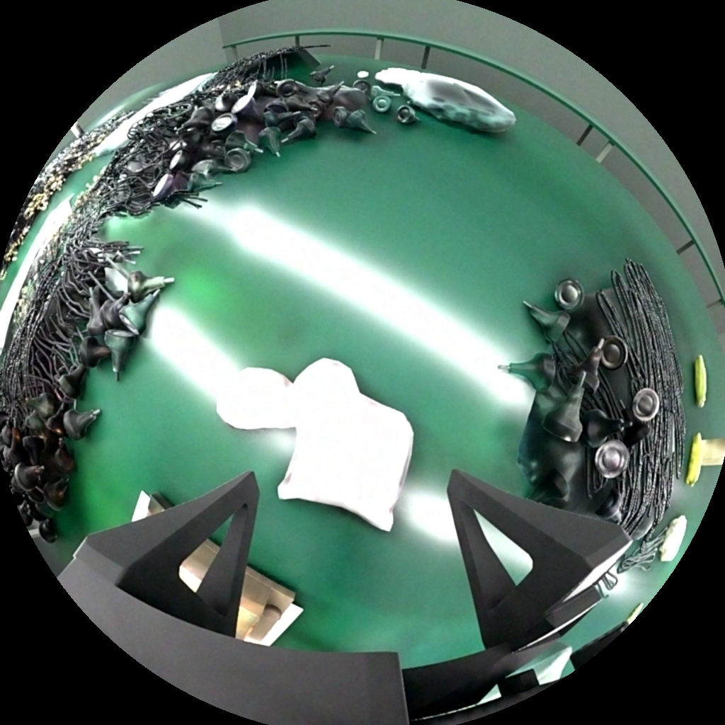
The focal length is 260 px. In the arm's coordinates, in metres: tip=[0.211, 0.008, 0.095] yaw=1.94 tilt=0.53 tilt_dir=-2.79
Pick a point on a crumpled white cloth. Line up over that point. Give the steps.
Crumpled white cloth: pixel (374, 447)
Going straight down, the gripper lands at: (353, 481)
Offset right in the image ≈ 0.010 m
Offset up in the image ≈ 0.015 m
Image right, in the arm's axes = (cos(yaw), sin(yaw)) = (cos(1.94), sin(1.94)) = (-0.361, 0.933)
Image up, in the arm's axes = (-sin(yaw), cos(yaw)) = (-0.933, -0.361)
Move = offset right × image right + offset up × image up = 0.010 × (-0.361, 0.933) + 0.015 × (-0.933, -0.361) = (-0.018, 0.004) m
Target = tip + move = (0.211, 0.008) + (-0.018, 0.004) = (0.193, 0.012) m
Distance to move = √((-0.018)² + 0.004²) = 0.018 m
Already lined up (within 0.02 m)? 0.018 < 0.02, so yes
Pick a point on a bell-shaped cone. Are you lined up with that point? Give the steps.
Bell-shaped cone: pixel (136, 324)
Going straight down, the gripper lands at: (353, 481)
Offset right in the image ≈ -0.155 m
Offset up in the image ≈ 0.087 m
Image right, in the arm's axes = (cos(yaw), sin(yaw)) = (cos(1.94), sin(1.94)) = (-0.361, 0.933)
Image up, in the arm's axes = (-sin(yaw), cos(yaw)) = (-0.933, -0.361)
Move = offset right × image right + offset up × image up = -0.155 × (-0.361, 0.933) + 0.087 × (-0.933, -0.361) = (-0.025, -0.176) m
Target = tip + move = (0.211, 0.008) + (-0.025, -0.176) = (0.186, -0.168) m
Distance to move = √((-0.025)² + (-0.176)²) = 0.178 m
Lined up (within 0.02 m)? 0.178 ≥ 0.02, so no
